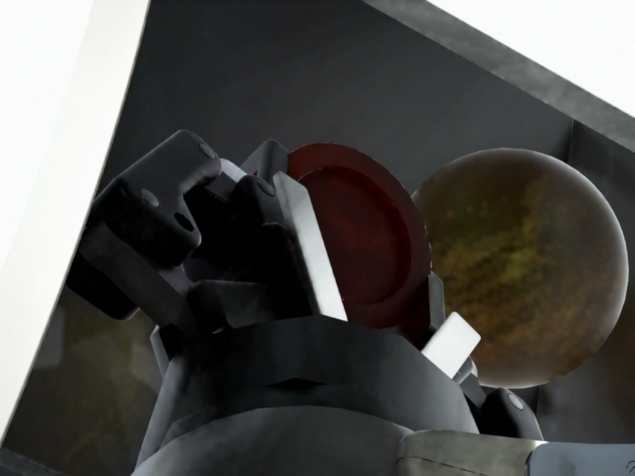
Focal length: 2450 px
- Report the depth value at the surface at (221, 162).
- About 59.8 cm.
- Compute the depth difference, the surface at (533, 130) minus the surface at (119, 206).
- About 25.0 cm.
- Out of the surface at (80, 434) and the surface at (179, 215), which one is the farther away?
- The surface at (80, 434).
